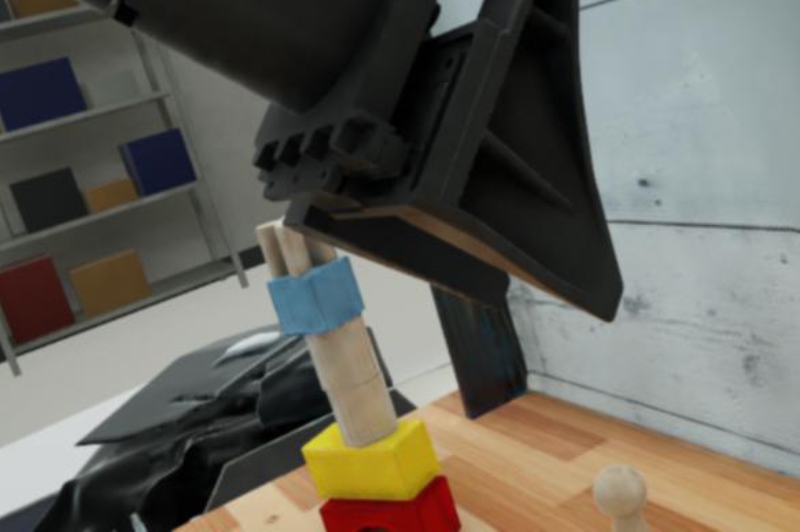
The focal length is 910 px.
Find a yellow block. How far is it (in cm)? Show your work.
Pixel: (395, 477)
Opposite edges: (307, 463), (437, 459)
Span in pixels = √((437 - 307)² + (463 - 459)²) = 130 px
Actual span ≈ 6.7 cm
Depth = focal length × actual span / span in pixels = 910 × 6.7 / 130 = 46.9 cm
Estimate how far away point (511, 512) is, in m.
0.457
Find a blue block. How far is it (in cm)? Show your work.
Pixel: (320, 306)
Opposite edges: (275, 313), (357, 286)
Span in pixels = √((357 - 275)² + (313 - 286)²) = 86 px
Actual span ≈ 4.1 cm
Depth = focal length × actual span / span in pixels = 910 × 4.1 / 86 = 43.4 cm
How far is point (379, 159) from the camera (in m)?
0.217
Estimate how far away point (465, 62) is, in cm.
21.9
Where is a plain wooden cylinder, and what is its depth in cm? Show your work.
Pixel: (378, 422)
Opposite edges: (355, 386), (374, 442)
Span in pixels = √((374 - 355)² + (442 - 386)²) = 59 px
Actual span ≈ 2.9 cm
Depth = focal length × actual span / span in pixels = 910 × 2.9 / 59 = 44.7 cm
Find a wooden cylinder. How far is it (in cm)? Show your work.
Pixel: (340, 355)
Opposite edges: (334, 329), (354, 386)
Span in pixels = √((354 - 334)² + (386 - 329)²) = 60 px
Actual span ≈ 3.0 cm
Depth = focal length × actual span / span in pixels = 910 × 3.0 / 60 = 45.5 cm
